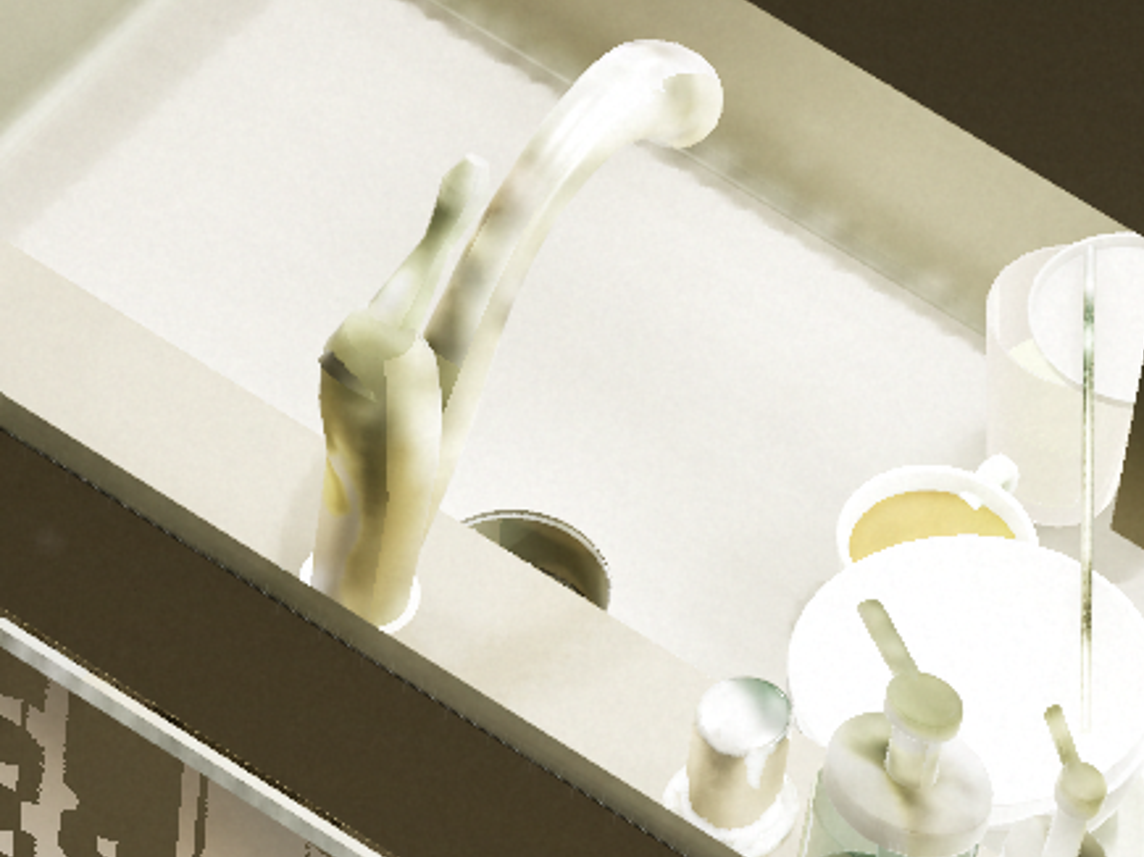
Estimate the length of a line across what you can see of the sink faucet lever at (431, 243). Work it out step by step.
Physical span ≈ 7.9 cm
Edges: (390, 325), (477, 155)
Span in the image = √((477 − 390)² + (325 − 155)²) = 191 px
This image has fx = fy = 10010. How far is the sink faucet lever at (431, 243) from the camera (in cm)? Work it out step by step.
Distance = focal length × physical span / span in the image = 10010 × 7.9 / 191 = 414.0 cm
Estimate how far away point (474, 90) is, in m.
4.688
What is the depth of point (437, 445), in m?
4.166
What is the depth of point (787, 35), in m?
4.603
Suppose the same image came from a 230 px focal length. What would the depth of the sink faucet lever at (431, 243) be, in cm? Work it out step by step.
Distance = focal length × physical span / span in the image = 230 × 7.9 / 191 = 9.5 cm
